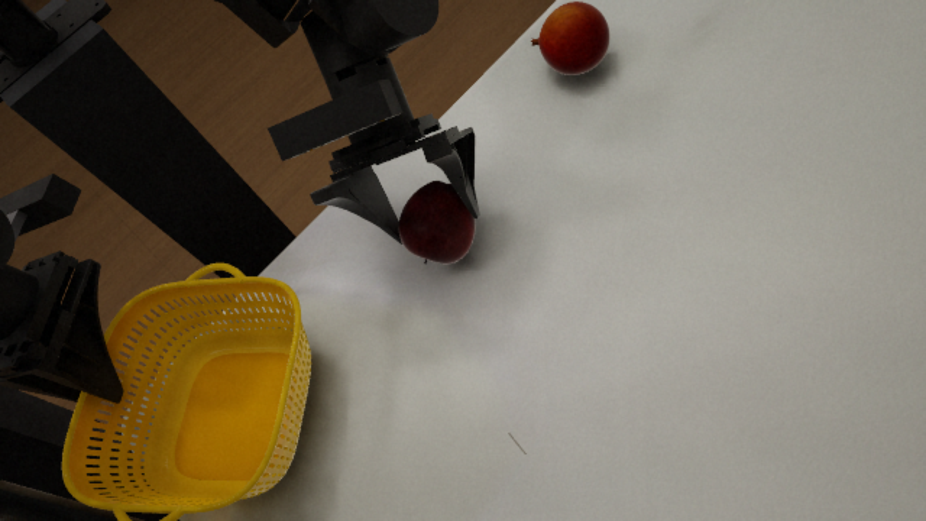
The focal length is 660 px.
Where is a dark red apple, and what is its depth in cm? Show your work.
Pixel: (437, 212)
Edge pixels: (413, 194), (458, 260)
Size in the image = sqrt((458 - 413)^2 + (260 - 194)^2) = 80 px
True size ≈ 7.2 cm
Depth = focal length * true size / size in the image = 660 * 7.2 / 80 = 59.4 cm
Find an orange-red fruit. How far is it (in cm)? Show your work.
Pixel: (562, 42)
Edge pixels: (548, 64), (600, 13)
Size in the image = sqrt((600 - 548)^2 + (64 - 13)^2) = 73 px
True size ≈ 6.9 cm
Depth = focal length * true size / size in the image = 660 * 6.9 / 73 = 62.4 cm
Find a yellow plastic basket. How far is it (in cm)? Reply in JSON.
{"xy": [239, 400], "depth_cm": 61.3}
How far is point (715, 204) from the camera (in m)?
0.583
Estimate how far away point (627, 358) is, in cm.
53.6
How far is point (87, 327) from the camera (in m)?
0.555
